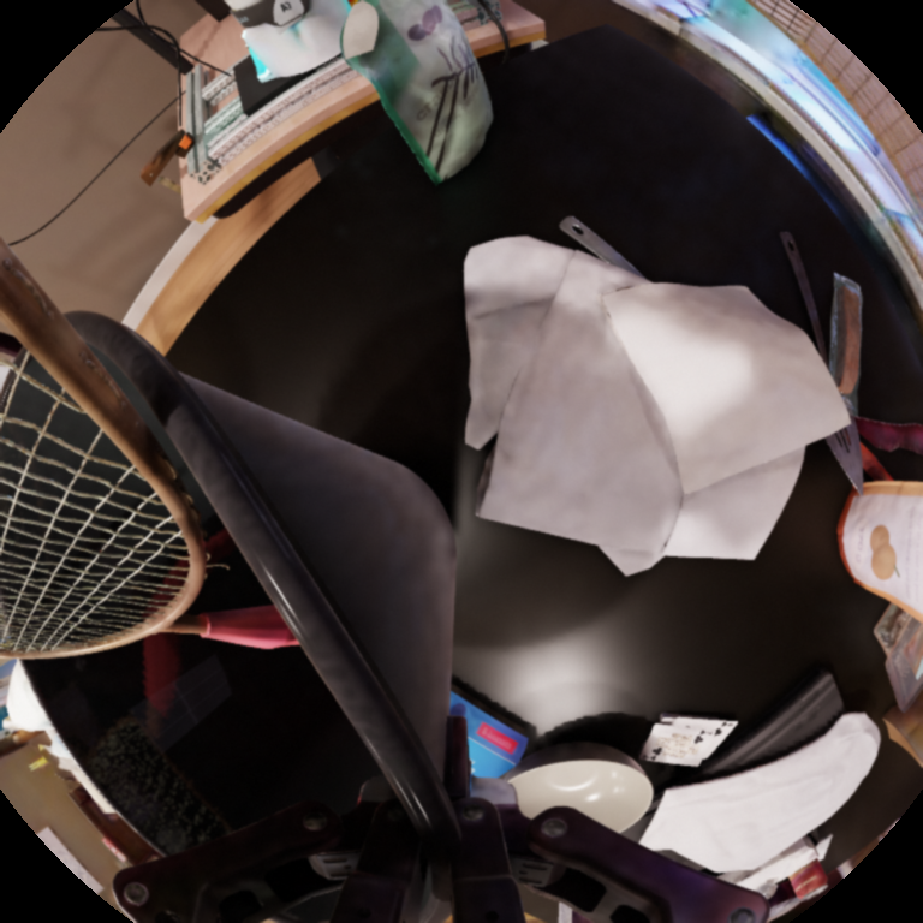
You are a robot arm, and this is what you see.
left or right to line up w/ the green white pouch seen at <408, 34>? left
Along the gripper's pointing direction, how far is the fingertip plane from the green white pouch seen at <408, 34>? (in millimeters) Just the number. 76
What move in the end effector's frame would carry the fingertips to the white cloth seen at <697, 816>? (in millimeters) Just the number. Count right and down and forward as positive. [278, 326, 132]
